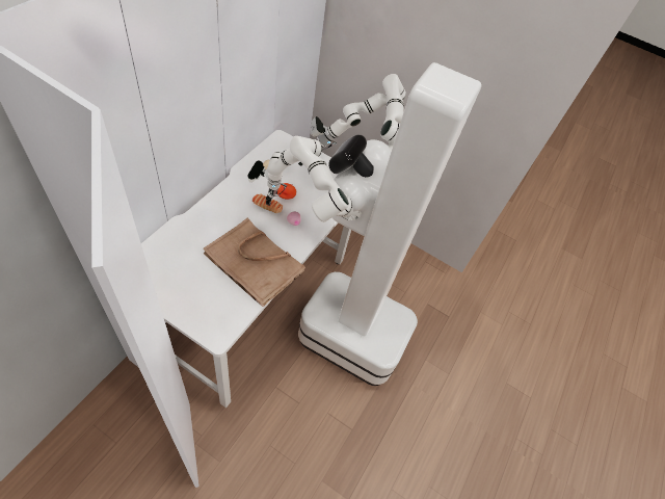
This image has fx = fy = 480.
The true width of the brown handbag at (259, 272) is 0.25 m.
